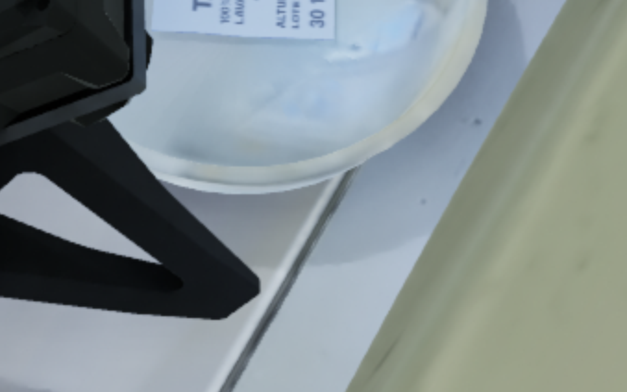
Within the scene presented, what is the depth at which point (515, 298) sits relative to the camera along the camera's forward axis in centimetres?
19.2

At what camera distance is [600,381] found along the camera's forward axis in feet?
0.605

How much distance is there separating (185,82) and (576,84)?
0.799ft

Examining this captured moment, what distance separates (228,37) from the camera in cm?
45.6

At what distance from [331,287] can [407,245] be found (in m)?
0.020

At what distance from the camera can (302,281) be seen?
1.408 feet

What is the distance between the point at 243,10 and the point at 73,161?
12.0cm

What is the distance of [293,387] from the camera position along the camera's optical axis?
417 millimetres

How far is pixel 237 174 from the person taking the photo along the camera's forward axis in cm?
41.8

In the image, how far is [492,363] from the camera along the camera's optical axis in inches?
7.42

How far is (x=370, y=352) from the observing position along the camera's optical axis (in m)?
0.222

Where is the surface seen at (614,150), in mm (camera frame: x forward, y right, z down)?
(200, 30, -5)

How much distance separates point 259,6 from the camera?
45.8 centimetres

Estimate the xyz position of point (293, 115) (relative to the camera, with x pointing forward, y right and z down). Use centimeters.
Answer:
(44.7, -0.5, -1.8)

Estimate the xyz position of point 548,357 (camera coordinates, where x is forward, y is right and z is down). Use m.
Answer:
(0.187, 0.022, 0.015)
